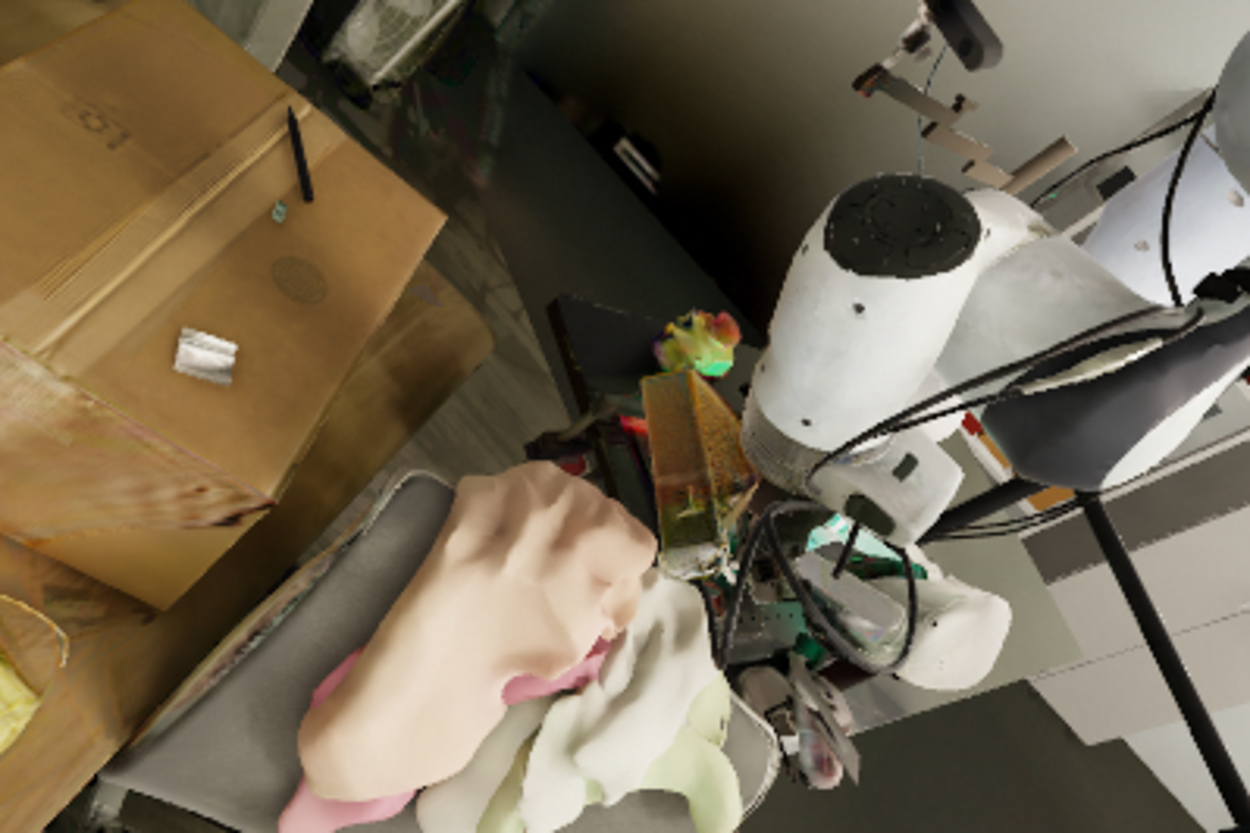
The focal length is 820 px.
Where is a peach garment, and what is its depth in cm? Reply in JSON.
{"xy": [455, 637], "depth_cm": 59.4}
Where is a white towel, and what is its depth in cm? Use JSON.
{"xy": [621, 740], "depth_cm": 61.1}
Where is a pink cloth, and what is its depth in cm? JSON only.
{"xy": [302, 815], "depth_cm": 67.3}
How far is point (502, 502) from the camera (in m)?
0.615
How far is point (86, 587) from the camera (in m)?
0.739
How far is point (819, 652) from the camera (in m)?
0.816
